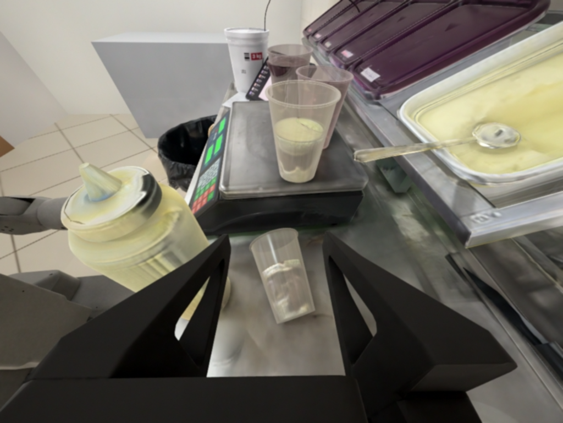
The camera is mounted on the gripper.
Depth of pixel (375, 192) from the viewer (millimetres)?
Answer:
422 millimetres
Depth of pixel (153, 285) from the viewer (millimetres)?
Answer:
64 millimetres
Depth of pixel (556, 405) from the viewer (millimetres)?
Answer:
203 millimetres
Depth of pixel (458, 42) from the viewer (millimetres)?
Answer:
212 millimetres
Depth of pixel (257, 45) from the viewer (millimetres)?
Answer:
701 millimetres
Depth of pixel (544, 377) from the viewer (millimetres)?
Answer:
216 millimetres
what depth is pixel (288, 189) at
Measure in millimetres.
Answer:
261 millimetres
